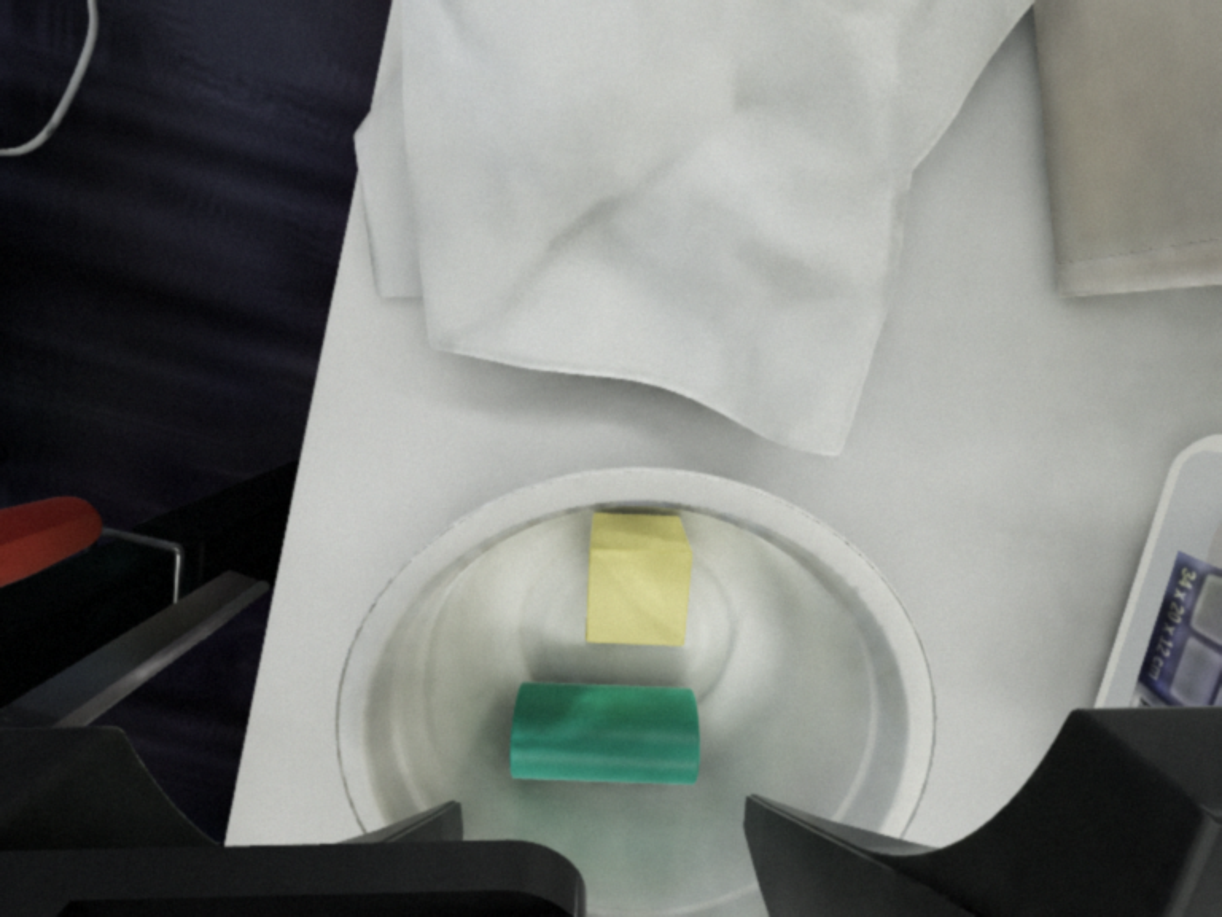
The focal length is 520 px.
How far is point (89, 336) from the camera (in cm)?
90.5
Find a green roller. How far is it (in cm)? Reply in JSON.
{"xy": [559, 729], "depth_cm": 16.5}
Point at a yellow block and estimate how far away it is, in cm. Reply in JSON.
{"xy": [642, 612], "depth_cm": 15.0}
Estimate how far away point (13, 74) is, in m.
0.813
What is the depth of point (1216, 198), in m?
0.117
